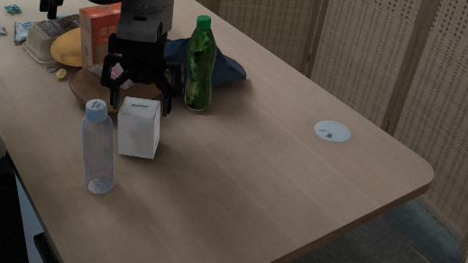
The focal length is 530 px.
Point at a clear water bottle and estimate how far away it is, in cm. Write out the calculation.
Pixel: (94, 180)
Edge pixels: (82, 155), (114, 154)
Span in pixels = sqrt((114 - 82)^2 + (155 - 154)^2) = 32 px
Real span ≈ 5.2 cm
Distance from the camera = focal length * real span / span in pixels = 530 * 5.2 / 32 = 86.1 cm
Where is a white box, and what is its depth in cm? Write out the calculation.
Pixel: (133, 114)
Edge pixels: (137, 156), (139, 98)
Span in pixels = sqrt((139 - 137)^2 + (156 - 98)^2) = 58 px
Real span ≈ 10.8 cm
Distance from the camera = focal length * real span / span in pixels = 530 * 10.8 / 58 = 98.7 cm
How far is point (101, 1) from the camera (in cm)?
79.6
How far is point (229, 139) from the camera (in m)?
1.04
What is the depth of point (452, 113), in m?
1.72
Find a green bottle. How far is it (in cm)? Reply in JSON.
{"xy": [201, 47], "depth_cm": 103.1}
